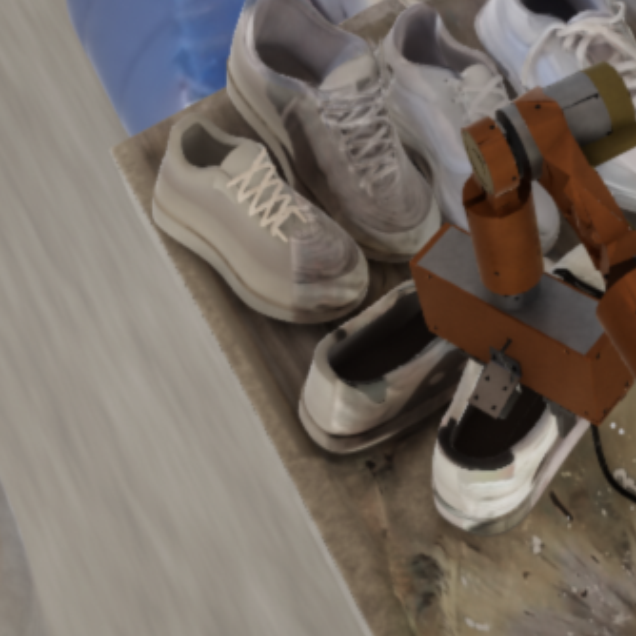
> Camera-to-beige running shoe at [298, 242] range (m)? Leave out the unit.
1.29
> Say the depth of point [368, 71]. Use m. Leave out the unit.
1.33
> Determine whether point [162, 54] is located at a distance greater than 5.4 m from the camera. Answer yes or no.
no
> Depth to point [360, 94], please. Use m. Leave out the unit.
1.31
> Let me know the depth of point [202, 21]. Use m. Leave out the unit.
2.26
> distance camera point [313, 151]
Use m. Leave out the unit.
1.35
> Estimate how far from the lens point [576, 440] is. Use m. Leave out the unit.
1.17
